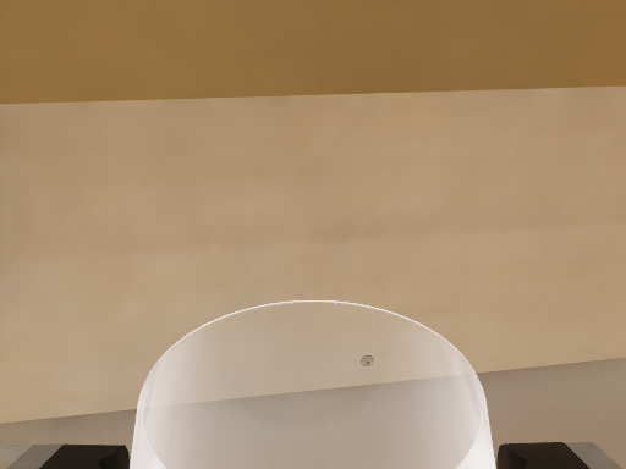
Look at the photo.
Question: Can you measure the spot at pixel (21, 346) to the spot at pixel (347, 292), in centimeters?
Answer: approximately 27.1 cm

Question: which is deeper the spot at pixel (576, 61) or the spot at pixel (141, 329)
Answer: the spot at pixel (141, 329)

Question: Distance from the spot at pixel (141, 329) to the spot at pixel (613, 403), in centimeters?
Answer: approximately 41.1 cm

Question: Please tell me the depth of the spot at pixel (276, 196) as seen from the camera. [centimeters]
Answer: approximately 40.5 cm

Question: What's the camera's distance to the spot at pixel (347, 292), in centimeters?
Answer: approximately 44.3 cm

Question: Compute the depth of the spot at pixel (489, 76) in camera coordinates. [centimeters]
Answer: approximately 9.9 cm

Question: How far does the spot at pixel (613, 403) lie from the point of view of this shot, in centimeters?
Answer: approximately 44.8 cm

